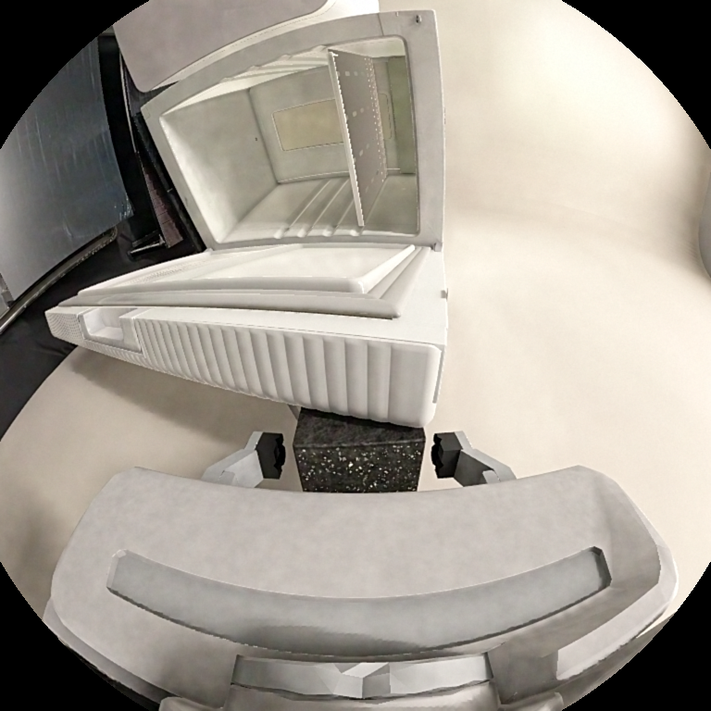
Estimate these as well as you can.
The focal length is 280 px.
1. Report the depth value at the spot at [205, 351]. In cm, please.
11.3cm
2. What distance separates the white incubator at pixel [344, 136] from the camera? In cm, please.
28.1cm
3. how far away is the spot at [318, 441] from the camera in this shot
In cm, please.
10.1cm
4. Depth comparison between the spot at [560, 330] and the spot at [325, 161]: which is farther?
the spot at [325, 161]
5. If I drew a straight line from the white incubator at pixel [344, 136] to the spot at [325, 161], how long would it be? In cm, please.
29.6cm
